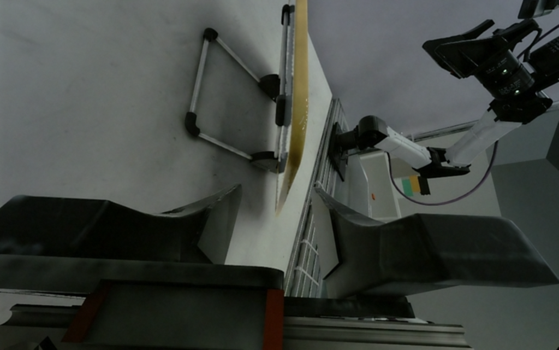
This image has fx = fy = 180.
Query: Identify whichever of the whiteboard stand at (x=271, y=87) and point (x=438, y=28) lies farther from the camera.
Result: point (x=438, y=28)
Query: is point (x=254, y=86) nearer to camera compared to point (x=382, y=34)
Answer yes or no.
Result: yes
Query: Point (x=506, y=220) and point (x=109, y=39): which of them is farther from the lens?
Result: point (x=109, y=39)
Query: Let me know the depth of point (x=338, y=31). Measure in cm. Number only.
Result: 65.8
